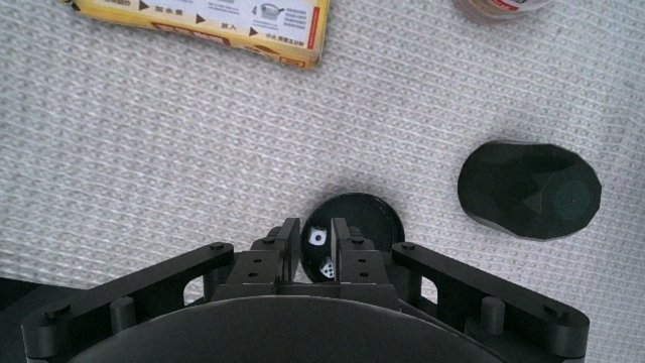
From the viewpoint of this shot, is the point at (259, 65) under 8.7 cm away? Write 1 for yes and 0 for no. 0
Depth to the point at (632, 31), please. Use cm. approx. 25.3 cm
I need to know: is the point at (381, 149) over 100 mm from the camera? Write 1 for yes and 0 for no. 1
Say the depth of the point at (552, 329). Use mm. approx. 66 mm
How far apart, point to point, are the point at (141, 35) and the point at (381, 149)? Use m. approx. 0.183 m
